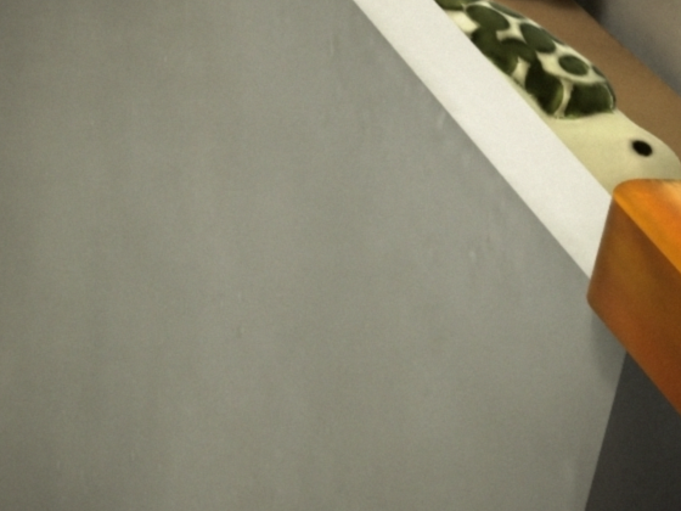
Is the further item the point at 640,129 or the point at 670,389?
the point at 640,129

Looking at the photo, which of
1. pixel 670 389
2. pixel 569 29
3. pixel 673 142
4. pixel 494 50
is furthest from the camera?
pixel 569 29

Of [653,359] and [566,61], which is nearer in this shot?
[653,359]

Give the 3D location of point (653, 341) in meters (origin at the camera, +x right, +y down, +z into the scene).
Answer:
(0.032, 0.009, 0.321)

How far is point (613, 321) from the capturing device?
32.9cm

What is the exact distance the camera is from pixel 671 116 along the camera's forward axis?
64.5cm

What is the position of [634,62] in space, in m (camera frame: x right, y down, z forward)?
(0.063, -0.041, 0.675)

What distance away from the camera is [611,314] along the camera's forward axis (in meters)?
0.330

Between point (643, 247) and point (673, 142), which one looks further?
point (673, 142)

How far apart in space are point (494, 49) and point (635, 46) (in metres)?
0.150

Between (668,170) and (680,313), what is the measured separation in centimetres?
24.0

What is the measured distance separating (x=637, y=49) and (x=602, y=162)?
14.5 cm

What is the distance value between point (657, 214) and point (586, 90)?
0.750 feet

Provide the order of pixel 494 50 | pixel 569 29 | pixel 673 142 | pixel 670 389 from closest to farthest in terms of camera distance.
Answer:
pixel 670 389 < pixel 494 50 < pixel 673 142 < pixel 569 29

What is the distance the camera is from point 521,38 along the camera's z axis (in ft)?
1.814

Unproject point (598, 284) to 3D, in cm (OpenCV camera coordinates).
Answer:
(2.7, 0.3, 33.3)

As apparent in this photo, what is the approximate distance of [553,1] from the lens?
2.301 feet

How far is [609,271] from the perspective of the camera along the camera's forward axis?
1.084 feet

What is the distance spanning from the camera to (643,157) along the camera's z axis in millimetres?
551

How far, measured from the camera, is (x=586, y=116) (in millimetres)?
555

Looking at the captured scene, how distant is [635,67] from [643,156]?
123 millimetres

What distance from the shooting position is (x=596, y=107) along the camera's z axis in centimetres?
55.7
